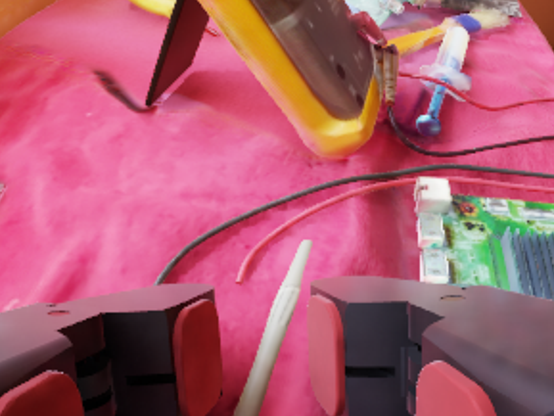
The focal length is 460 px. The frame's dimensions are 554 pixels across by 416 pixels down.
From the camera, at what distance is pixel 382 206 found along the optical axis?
0.720ft

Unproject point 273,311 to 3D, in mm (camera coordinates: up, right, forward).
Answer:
(-40, -2, 175)

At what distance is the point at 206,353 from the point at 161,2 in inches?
13.40

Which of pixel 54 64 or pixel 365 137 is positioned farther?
pixel 54 64

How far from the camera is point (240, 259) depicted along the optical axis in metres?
0.20

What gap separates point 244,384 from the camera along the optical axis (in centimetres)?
15.8

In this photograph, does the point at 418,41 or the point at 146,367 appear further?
the point at 418,41

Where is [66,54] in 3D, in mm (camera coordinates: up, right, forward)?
(126, -178, 345)

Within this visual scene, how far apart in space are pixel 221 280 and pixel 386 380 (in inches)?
3.94

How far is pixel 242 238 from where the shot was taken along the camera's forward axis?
8.44 inches

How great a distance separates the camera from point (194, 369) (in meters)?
0.12

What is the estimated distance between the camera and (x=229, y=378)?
16.1 centimetres

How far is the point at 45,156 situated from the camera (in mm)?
254

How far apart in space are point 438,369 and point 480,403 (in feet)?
0.04

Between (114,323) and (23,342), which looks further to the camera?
(114,323)

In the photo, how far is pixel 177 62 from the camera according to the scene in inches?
10.79

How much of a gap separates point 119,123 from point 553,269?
25.4cm
